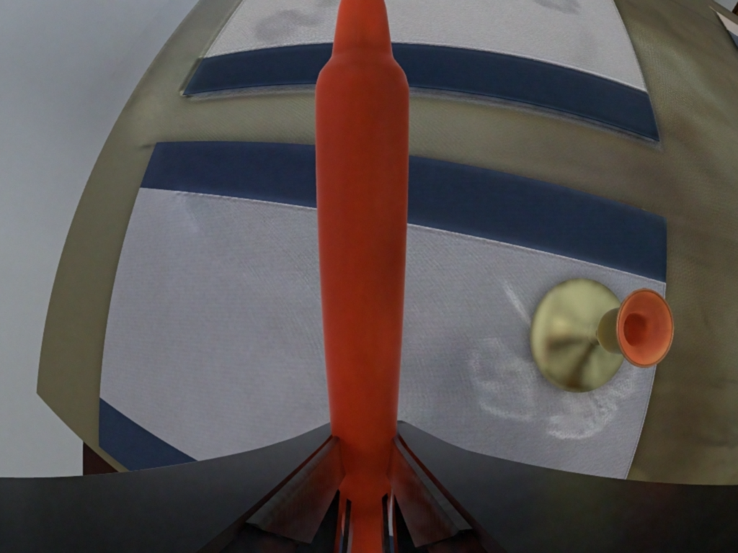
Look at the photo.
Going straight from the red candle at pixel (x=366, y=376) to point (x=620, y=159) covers 27 cm.
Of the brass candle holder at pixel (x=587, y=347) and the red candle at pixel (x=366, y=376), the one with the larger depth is the brass candle holder.
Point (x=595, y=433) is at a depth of 17 cm.
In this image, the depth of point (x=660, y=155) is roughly 20 cm.
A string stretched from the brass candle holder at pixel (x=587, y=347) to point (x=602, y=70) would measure 24 cm.
